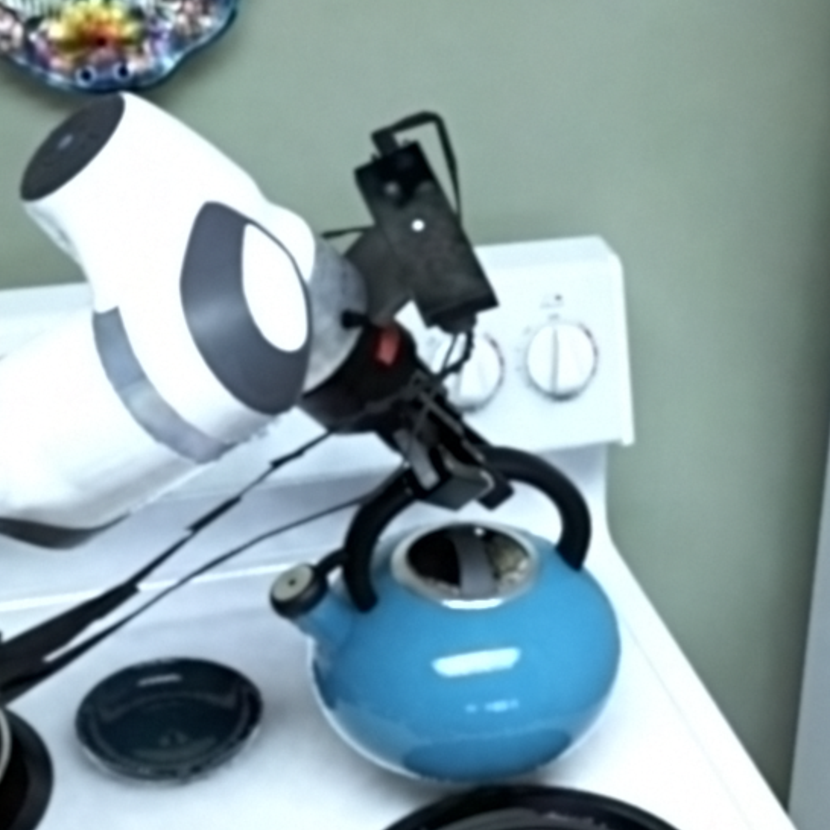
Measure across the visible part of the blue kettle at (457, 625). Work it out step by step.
Actual size ≈ 19.1 cm
Endpoints: (317, 696), (588, 559)
Apparent size = √((588 - 317)² + (696 - 559)²) = 304 px
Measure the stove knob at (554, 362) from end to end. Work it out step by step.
Actual size ≈ 5.1 cm
Endpoints: (535, 382), (583, 335)
Apparent size = √((583 - 535)² + (382 - 335)²) = 67 px
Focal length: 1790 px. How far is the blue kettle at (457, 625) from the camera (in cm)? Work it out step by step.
Distance = focal length × actual size / apparent size = 1790 × 19.1 / 304 = 112.5 cm
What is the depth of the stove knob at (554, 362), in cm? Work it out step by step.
Distance = focal length × actual size / apparent size = 1790 × 5.1 / 67 = 136.3 cm
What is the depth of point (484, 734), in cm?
107.8
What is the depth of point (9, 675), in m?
0.721
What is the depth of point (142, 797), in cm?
117.0
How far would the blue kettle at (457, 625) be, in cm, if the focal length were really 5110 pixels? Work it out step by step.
Distance = focal length × actual size / apparent size = 5110 × 19.1 / 304 = 321.1 cm
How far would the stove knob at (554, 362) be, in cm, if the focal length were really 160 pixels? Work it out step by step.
Distance = focal length × actual size / apparent size = 160 × 5.1 / 67 = 12.2 cm
